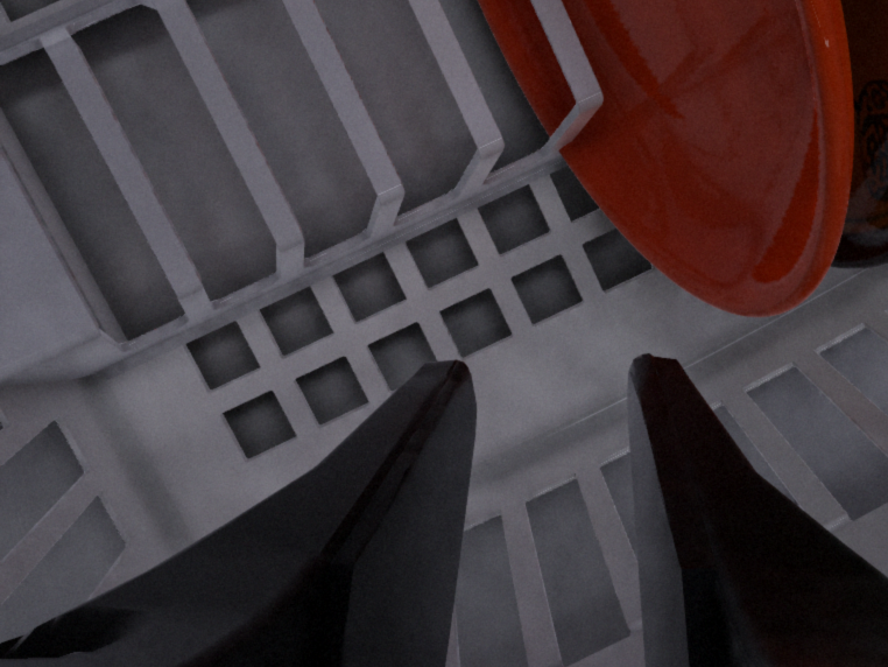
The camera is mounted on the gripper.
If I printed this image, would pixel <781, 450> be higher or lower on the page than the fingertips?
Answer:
lower
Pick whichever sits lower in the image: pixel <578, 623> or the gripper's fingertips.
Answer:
pixel <578, 623>
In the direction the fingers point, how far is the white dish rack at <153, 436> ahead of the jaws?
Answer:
77 millimeters
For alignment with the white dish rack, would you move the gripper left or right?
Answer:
left
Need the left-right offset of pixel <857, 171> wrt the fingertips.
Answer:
right by 58 millimeters
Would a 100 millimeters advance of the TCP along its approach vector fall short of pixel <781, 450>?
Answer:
no
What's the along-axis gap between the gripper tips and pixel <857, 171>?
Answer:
87 millimeters
